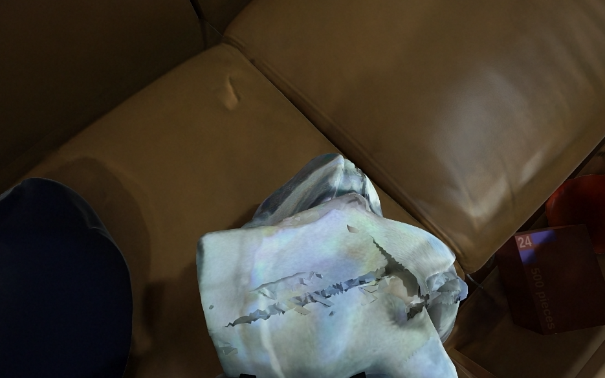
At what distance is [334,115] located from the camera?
39.8cm

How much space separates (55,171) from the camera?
1.265 ft

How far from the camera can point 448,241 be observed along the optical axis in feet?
1.136

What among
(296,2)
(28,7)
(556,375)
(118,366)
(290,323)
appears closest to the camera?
(290,323)

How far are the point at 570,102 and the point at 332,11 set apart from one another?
335 mm

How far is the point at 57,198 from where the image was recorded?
314 mm

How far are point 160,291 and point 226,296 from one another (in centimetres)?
26.7

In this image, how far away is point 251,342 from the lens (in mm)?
114

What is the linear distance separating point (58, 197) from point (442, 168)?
434 mm

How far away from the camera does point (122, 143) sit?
393 mm

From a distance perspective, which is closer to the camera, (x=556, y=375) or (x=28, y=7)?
(x=28, y=7)

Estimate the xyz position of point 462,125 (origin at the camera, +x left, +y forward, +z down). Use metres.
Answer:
(-0.198, 0.355, -0.078)

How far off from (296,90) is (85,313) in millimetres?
354

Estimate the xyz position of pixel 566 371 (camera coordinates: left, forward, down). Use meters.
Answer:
(-0.561, 0.599, 0.389)

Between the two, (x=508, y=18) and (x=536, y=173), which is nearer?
(x=536, y=173)

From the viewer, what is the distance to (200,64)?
425 mm

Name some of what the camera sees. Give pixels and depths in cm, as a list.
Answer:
- dark maroon carton [565, 274]: 55.8 cm

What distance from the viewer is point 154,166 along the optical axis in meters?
0.381
